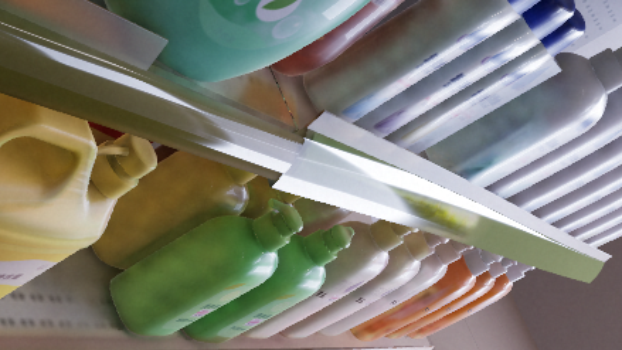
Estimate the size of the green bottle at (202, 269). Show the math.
Real span: about 15.0 cm
Edge pixels: (120, 317), (257, 238)
Span in pixels = sqrt((257 - 120)^2 + (317 - 238)^2) = 158 px
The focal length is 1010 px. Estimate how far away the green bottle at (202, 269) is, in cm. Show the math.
Depth = focal length * real span / span in pixels = 1010 * 15.0 / 158 = 95.9 cm
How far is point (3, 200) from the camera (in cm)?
56.4
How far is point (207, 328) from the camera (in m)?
1.04
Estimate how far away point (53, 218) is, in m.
0.60
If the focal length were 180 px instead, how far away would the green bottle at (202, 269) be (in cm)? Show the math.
Depth = focal length * real span / span in pixels = 180 * 15.0 / 158 = 17.1 cm
